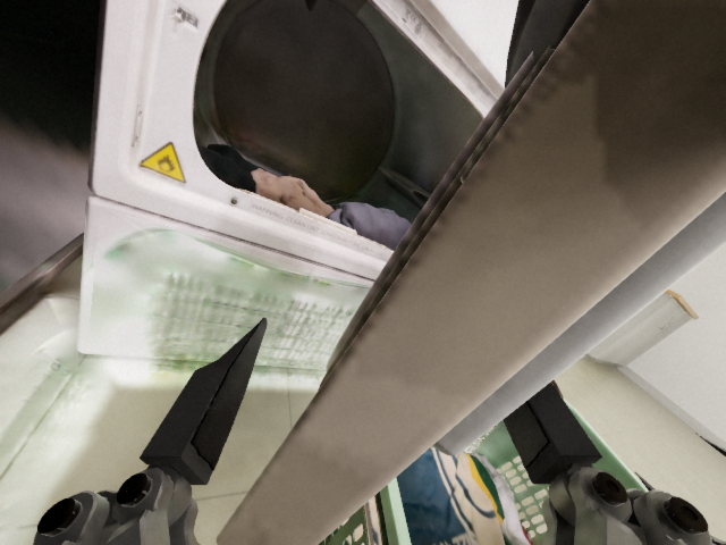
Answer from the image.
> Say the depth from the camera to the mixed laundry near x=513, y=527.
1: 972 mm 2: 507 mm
2
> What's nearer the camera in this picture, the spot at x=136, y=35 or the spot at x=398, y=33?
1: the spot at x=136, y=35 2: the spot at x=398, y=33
1
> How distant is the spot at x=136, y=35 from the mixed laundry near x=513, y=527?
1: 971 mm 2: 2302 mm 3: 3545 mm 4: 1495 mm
1
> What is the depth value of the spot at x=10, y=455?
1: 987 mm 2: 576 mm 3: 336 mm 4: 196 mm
3
